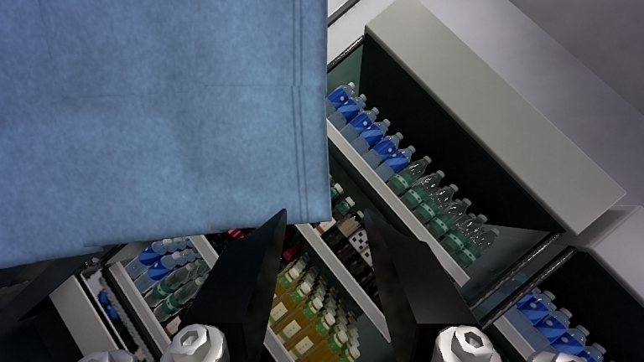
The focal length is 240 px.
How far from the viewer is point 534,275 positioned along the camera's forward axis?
0.78 metres

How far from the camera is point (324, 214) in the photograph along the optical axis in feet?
0.49

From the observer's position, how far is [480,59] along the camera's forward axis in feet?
2.66

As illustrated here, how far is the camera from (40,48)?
0.12 metres

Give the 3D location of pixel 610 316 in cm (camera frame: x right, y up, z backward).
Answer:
(99.8, -46.8, -84.6)

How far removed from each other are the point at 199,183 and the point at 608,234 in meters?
1.09

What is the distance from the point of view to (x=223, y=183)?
14.1 centimetres

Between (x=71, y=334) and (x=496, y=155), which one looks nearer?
(x=496, y=155)

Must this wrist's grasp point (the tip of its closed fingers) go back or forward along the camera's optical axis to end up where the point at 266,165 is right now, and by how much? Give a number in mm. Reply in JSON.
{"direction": "forward", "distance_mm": 37}

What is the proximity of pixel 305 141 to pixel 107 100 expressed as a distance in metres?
0.11

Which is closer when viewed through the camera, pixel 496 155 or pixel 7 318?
pixel 496 155

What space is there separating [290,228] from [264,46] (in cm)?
133.5

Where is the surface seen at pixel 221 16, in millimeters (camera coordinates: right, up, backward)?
(-54, 88, -131)

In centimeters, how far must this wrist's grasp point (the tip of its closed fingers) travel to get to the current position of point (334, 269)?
87.8

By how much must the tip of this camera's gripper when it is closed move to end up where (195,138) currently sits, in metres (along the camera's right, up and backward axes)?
(-0.072, 0.038, -0.032)

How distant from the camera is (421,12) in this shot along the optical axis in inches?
33.43

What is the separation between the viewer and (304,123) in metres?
0.14

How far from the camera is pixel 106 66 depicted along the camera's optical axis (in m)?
0.13

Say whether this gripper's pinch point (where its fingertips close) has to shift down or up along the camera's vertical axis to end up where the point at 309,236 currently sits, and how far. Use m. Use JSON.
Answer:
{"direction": "down", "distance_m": 0.201}

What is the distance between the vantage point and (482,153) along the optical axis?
0.80m

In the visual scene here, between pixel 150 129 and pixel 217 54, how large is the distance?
0.182 ft

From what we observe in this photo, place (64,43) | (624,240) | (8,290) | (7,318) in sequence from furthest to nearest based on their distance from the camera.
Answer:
(7,318) > (8,290) > (624,240) > (64,43)

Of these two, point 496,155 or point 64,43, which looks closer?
point 64,43

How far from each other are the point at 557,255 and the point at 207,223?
3.479 ft

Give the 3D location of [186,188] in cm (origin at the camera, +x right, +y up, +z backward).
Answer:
(-7.7, -0.4, -14.0)

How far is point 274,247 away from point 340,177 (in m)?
1.35

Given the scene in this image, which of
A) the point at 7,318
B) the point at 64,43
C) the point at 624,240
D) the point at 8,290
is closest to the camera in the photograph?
the point at 64,43
